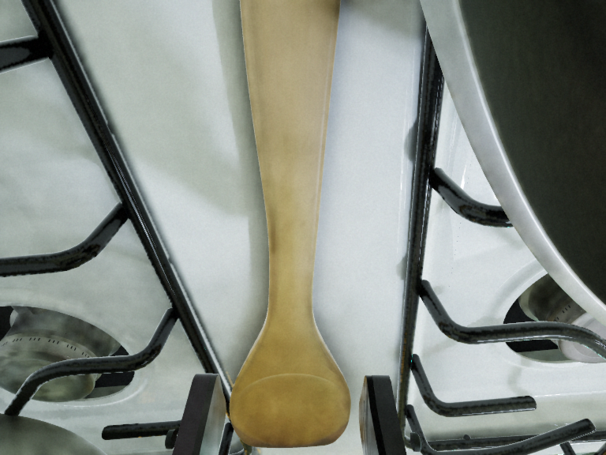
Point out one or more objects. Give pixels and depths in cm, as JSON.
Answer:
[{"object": "stove grate", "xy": [417, 247], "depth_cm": 14.5}, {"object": "wooden spoon", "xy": [275, 402], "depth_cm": 20.8}]

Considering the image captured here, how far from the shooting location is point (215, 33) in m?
0.100

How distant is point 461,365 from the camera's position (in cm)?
24.2

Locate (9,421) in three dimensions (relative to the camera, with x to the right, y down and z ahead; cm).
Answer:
(-13.4, 8.9, 16.3)

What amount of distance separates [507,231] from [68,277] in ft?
0.742

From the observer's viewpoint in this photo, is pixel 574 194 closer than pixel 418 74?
Yes

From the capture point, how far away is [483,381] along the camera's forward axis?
0.833ft

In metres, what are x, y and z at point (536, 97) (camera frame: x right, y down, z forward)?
(0.037, -0.021, 0.057)

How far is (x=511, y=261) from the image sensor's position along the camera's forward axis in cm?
18.6

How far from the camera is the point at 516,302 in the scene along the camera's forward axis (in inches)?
11.28

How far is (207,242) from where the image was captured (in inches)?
5.67

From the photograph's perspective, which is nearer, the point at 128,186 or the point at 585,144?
the point at 585,144

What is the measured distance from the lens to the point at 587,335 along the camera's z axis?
139mm

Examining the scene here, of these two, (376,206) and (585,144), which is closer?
(585,144)

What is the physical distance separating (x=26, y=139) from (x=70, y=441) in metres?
0.139

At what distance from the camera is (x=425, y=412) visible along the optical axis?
0.884 feet

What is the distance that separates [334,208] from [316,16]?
0.066 m

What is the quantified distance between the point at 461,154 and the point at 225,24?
0.344 feet
